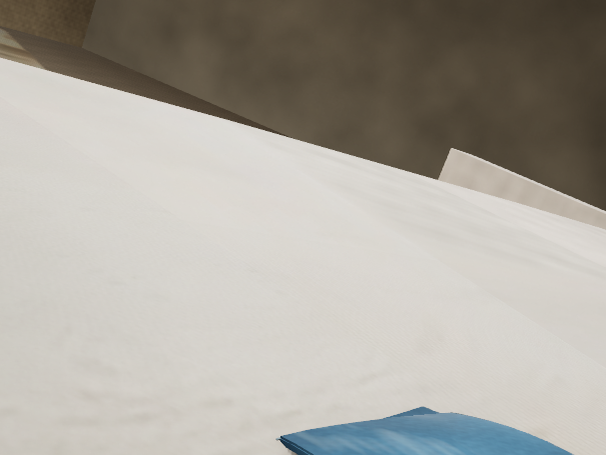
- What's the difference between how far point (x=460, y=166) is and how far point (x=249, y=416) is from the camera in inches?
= 56.2
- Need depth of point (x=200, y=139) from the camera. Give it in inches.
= 19.1
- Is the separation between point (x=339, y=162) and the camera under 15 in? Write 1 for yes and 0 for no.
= 0
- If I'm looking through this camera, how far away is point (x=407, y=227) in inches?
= 17.7
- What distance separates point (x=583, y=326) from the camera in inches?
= 14.0
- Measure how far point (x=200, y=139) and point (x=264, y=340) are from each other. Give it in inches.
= 12.4
